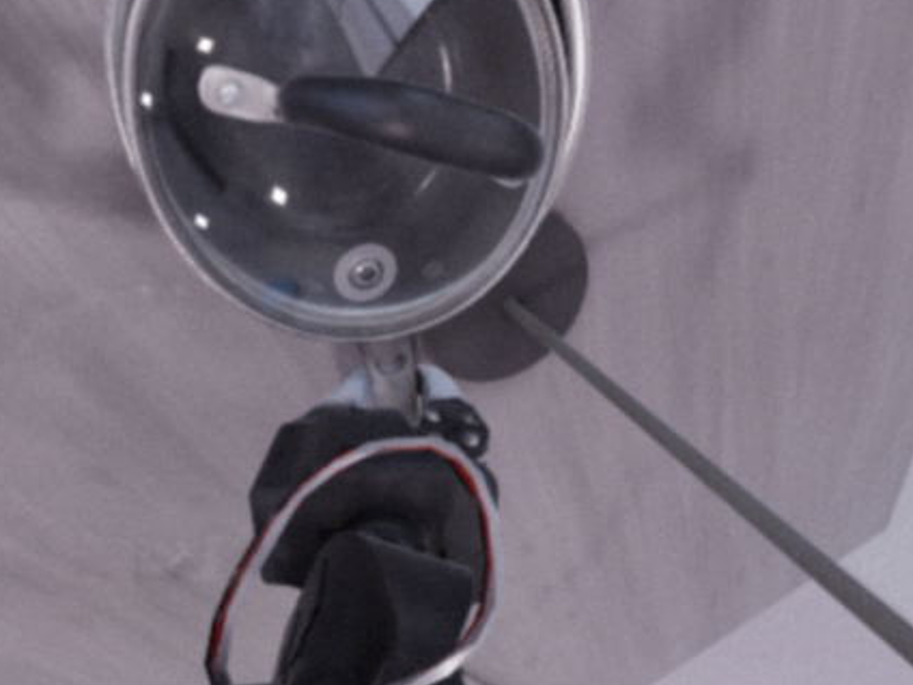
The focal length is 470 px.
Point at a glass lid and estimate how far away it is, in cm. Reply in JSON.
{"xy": [326, 119], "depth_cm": 10.0}
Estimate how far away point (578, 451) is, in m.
0.413
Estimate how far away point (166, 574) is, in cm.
32.1
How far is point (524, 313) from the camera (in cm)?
27.1
